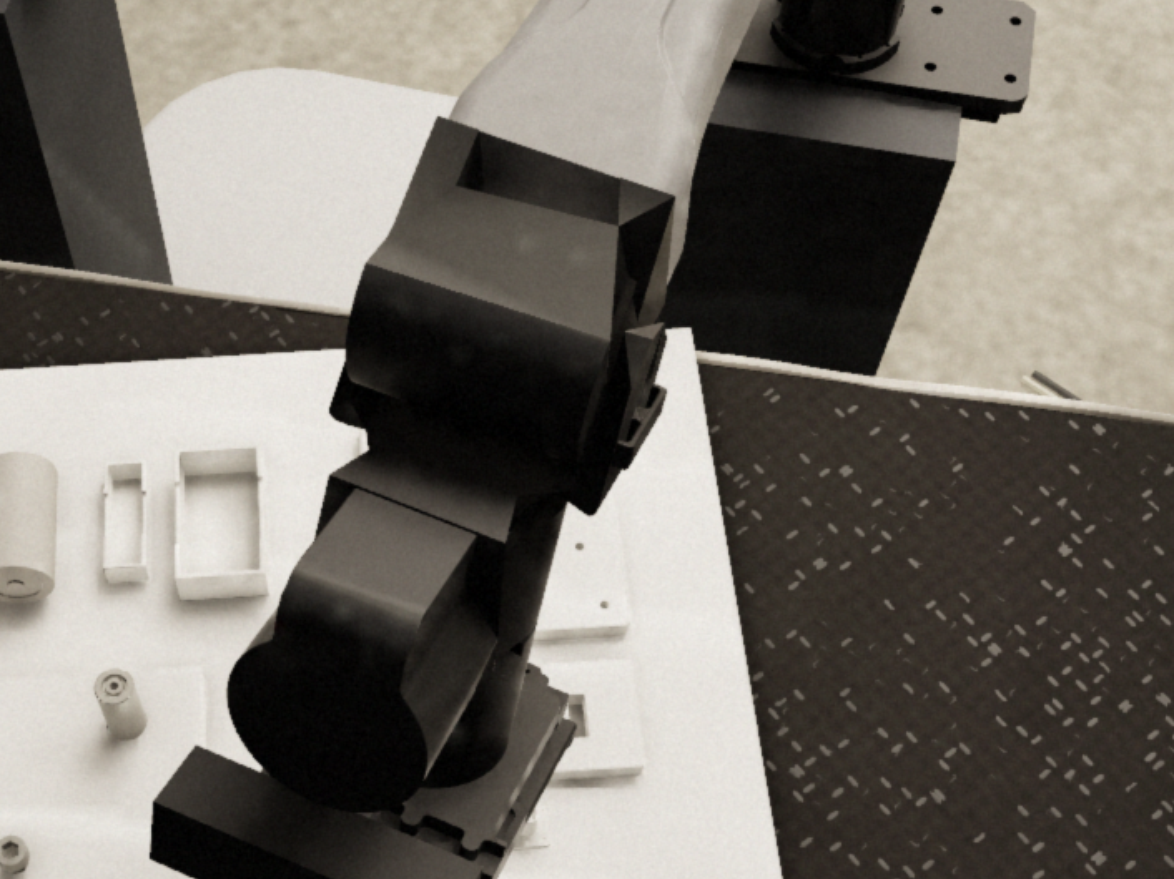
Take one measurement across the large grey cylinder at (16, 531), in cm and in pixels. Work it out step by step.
Real size ≈ 6.6 cm
Edge pixels: (15, 602), (19, 452)
Size in the image = √((19 - 15)² + (602 - 452)²) = 150 px
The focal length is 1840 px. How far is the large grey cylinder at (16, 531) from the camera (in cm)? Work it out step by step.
Distance from the camera = focal length × real size / size in the image = 1840 × 6.6 / 150 = 81.0 cm
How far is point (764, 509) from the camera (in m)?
0.824
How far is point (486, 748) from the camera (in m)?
0.566
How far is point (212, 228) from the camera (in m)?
1.536
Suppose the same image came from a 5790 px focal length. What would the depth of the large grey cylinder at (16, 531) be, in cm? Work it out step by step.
Distance from the camera = focal length × real size / size in the image = 5790 × 6.6 / 150 = 254.8 cm
